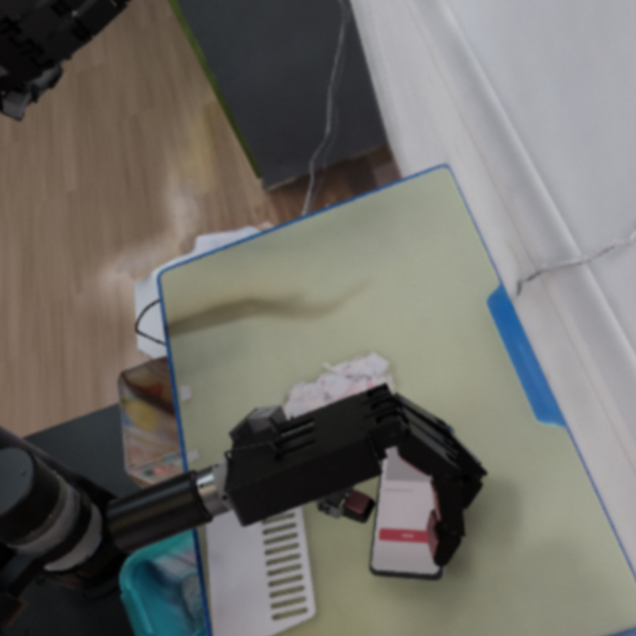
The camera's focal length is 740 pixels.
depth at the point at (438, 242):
98.7 centimetres
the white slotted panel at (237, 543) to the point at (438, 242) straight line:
46.3 centimetres
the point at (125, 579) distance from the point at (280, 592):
25.1 centimetres
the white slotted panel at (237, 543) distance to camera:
83.8 centimetres
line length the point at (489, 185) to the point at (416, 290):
20.7 centimetres
